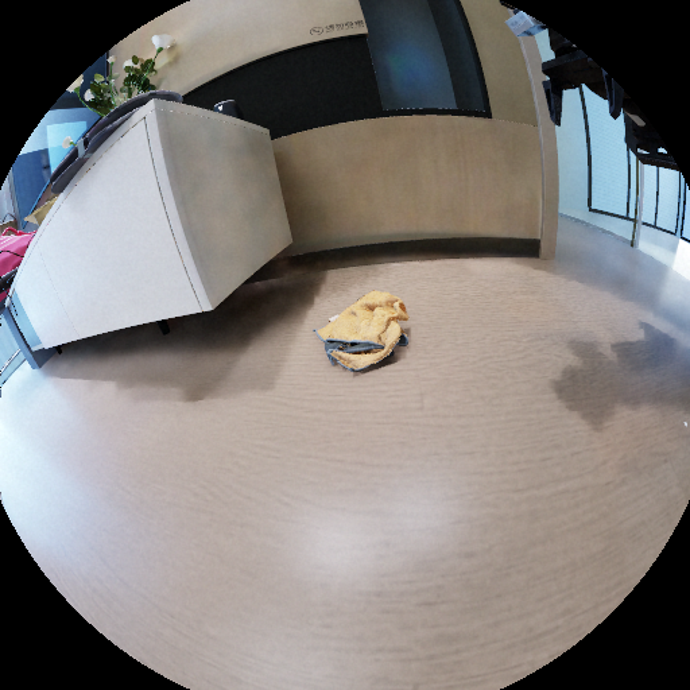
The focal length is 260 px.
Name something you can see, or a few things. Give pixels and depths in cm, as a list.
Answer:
- orange cloth [369,330]: 33.1 cm

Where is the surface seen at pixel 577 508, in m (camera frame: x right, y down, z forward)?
(0.196, 0.138, 0.125)

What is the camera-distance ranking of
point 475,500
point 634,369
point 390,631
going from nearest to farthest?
point 390,631 < point 475,500 < point 634,369

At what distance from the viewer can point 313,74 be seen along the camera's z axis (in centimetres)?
37.9

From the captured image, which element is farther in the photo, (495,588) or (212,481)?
(212,481)

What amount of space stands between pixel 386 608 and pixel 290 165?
0.77 metres

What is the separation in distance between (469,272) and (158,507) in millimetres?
688

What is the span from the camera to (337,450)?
9.34 inches

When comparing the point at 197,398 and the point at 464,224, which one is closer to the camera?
the point at 197,398

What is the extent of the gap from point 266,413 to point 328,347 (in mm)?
122

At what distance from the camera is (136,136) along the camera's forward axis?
171 mm

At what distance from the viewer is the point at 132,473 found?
225mm

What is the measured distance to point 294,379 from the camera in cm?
33.7

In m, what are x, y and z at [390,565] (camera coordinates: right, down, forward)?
(0.033, 0.161, 0.140)

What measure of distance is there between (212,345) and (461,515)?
47.5 centimetres

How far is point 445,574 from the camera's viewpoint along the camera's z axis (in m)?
0.12

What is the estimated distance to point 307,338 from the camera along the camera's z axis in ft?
1.36

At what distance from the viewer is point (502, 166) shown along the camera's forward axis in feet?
1.51
